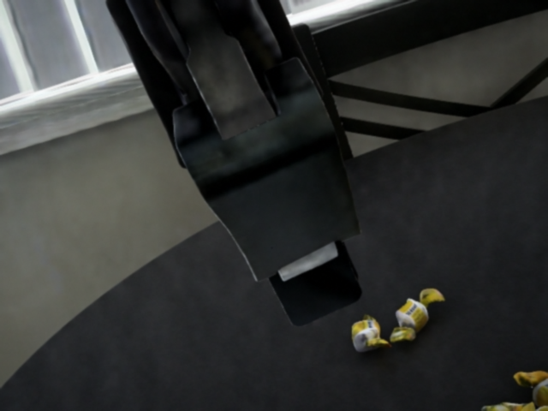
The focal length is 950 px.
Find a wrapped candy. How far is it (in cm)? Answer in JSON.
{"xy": [365, 336], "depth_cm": 58.4}
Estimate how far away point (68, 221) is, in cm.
117.7
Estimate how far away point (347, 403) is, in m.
0.538
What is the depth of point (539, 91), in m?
1.246
